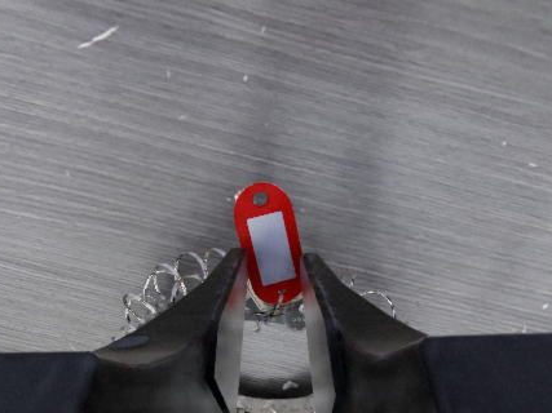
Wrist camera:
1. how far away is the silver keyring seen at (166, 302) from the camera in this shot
0.184 metres
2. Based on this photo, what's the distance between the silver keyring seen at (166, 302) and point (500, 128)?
0.203 metres
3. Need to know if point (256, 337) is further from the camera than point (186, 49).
Yep
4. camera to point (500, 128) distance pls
0.212 metres
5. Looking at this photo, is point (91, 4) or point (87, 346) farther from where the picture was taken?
Point (87, 346)
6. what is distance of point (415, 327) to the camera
0.240 metres
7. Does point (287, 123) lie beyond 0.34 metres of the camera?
Nope
